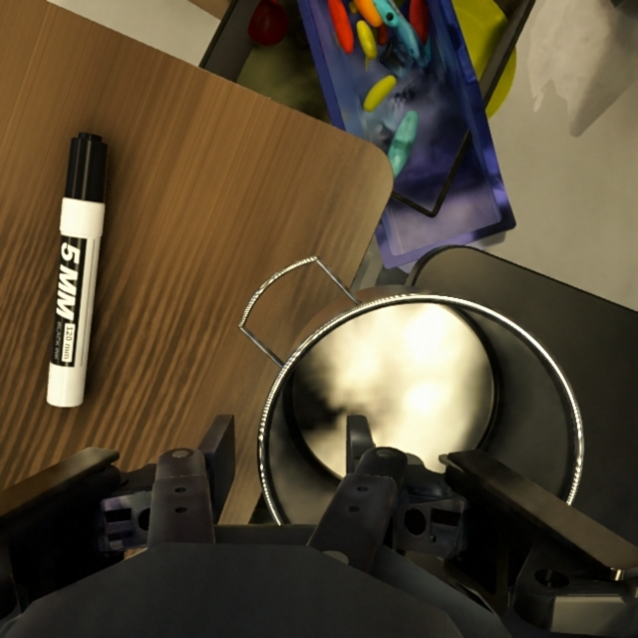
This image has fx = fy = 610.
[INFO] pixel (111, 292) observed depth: 27.3 centimeters
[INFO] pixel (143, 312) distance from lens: 27.4 centimeters
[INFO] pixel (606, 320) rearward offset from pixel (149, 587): 18.1 centimeters
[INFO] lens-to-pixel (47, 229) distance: 26.8 centimeters
